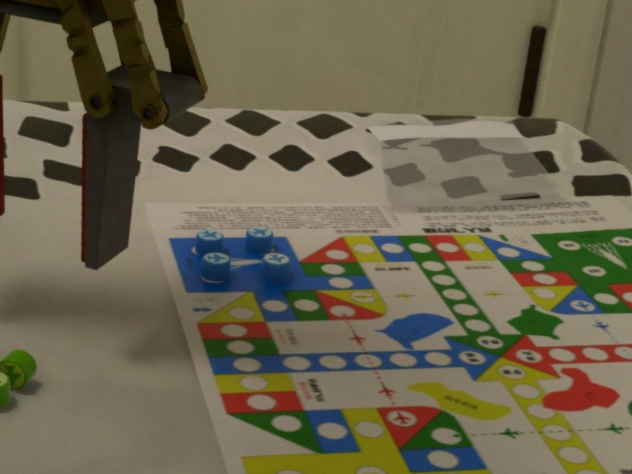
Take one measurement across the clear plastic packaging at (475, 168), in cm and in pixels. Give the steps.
True size ~ 8.7 cm
Opposite edges: (382, 171), (544, 167)
Size in the image = sqrt((544 - 382)**2 + (171 - 167)**2) = 162 px
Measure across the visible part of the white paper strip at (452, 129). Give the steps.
True size ~ 8.4 cm
Opposite edges: (371, 132), (516, 128)
Size in the image = sqrt((516 - 371)**2 + (132 - 128)**2) = 145 px
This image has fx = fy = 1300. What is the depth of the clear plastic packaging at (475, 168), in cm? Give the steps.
Distance from the camera = focal length * true size / size in the image = 1300 * 8.7 / 162 = 69.8 cm
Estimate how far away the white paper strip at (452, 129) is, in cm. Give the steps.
Distance from the camera = focal length * true size / size in the image = 1300 * 8.4 / 145 = 75.3 cm
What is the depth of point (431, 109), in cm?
164.7
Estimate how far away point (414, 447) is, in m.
0.436
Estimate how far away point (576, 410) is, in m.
0.466
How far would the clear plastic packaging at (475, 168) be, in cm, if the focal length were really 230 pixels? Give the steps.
Distance from the camera = focal length * true size / size in the image = 230 * 8.7 / 162 = 12.4 cm
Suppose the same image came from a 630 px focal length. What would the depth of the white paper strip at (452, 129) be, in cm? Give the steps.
Distance from the camera = focal length * true size / size in the image = 630 * 8.4 / 145 = 36.5 cm
